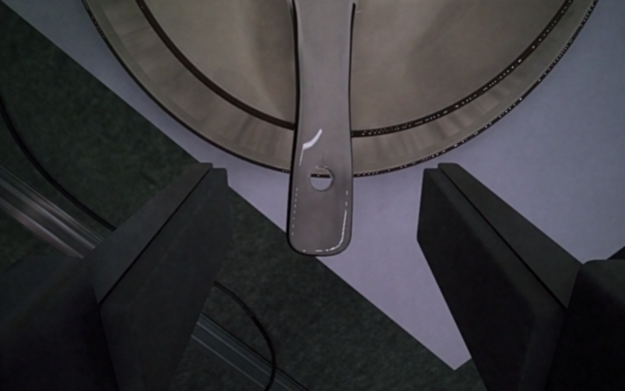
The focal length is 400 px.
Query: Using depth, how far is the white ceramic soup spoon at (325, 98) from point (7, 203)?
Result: The real-world distance between the white ceramic soup spoon at (325, 98) and point (7, 203) is approximately 98.1 cm.
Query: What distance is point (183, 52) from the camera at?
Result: The depth at point (183, 52) is 10.0 cm.
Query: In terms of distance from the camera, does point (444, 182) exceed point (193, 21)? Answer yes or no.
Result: no
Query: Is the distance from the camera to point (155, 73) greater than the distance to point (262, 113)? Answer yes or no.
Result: yes
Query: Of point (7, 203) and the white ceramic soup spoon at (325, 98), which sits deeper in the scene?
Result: When point (7, 203) and the white ceramic soup spoon at (325, 98) are compared by camera distance, the farther is point (7, 203).
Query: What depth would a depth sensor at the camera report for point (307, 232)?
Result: The photo places point (307, 232) at a depth of 10.0 cm.
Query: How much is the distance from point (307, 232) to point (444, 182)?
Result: The 3D distance between point (307, 232) and point (444, 182) comes to 3.7 cm.
